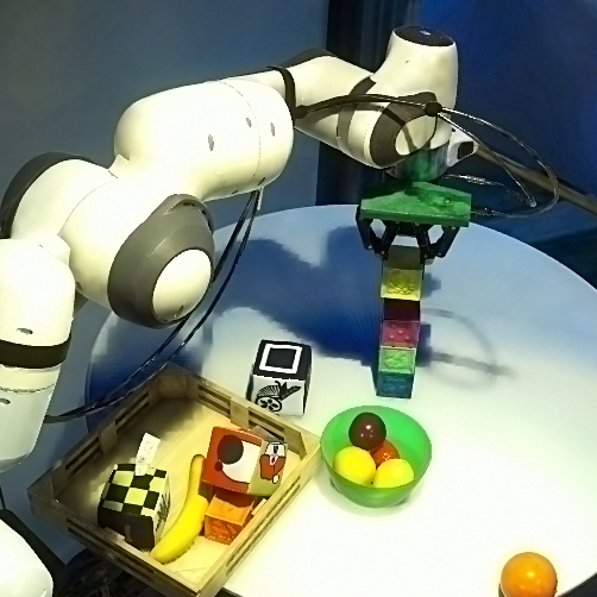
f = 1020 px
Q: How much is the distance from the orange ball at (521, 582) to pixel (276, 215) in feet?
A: 3.0 ft
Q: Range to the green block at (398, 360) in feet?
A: 5.0 ft
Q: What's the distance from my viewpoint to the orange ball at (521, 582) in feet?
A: 4.1 ft
